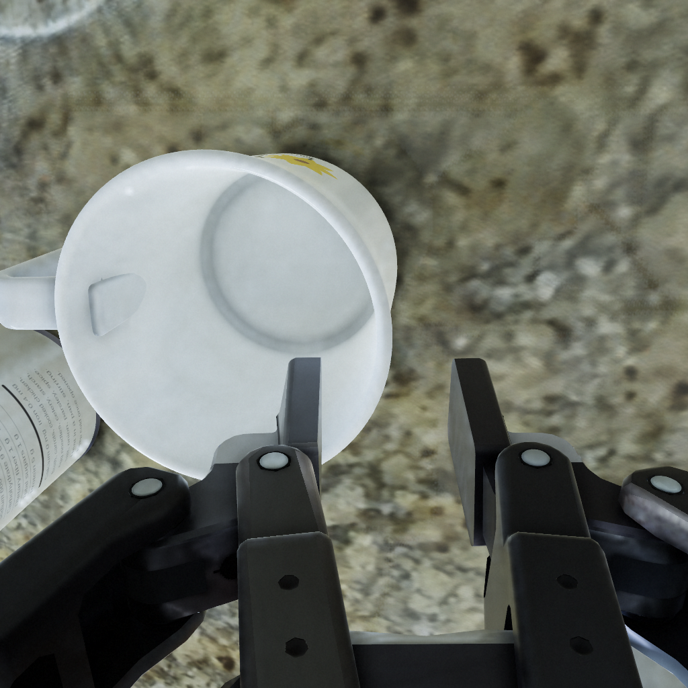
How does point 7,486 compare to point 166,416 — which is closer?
point 166,416

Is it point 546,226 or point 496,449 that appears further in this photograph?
point 546,226

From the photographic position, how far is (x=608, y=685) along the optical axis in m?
0.07

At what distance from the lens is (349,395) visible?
203 mm

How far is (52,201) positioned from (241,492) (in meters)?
0.22

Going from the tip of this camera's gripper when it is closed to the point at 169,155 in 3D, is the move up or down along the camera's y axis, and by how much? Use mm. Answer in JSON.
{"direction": "up", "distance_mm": 59}

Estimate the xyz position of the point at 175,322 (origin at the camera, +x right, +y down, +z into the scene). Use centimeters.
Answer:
(-6.0, -0.7, 24.2)

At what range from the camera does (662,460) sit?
0.881 feet

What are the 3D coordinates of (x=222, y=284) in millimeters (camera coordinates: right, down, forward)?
(-48, -24, 270)

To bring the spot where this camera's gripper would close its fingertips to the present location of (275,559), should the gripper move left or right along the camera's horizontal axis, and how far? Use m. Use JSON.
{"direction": "left", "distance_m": 0.018}

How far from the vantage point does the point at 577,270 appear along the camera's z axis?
250mm

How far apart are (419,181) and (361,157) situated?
2.3 centimetres

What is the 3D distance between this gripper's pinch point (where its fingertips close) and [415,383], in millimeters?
123

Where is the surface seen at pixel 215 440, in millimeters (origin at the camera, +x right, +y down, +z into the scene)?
(-40, 30, 213)

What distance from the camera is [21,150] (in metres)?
0.27

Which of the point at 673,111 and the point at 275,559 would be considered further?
the point at 673,111

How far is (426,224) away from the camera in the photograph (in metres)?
0.25

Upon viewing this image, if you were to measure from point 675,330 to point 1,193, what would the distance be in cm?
27.0

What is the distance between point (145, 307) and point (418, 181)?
0.11 metres

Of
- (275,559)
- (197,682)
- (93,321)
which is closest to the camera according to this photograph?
(275,559)

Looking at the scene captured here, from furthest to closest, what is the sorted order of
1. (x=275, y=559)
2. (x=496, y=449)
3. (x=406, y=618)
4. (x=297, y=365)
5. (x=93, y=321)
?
(x=406, y=618) > (x=93, y=321) > (x=297, y=365) > (x=496, y=449) > (x=275, y=559)

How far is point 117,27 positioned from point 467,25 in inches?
4.96

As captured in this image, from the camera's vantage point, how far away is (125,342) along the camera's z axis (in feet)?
0.70

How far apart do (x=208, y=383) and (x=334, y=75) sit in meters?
0.12

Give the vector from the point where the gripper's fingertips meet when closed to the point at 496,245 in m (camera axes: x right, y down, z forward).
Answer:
(0.047, -0.048, 0.097)

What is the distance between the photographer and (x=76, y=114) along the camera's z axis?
26.3cm

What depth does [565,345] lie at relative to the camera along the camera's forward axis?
26.0 centimetres
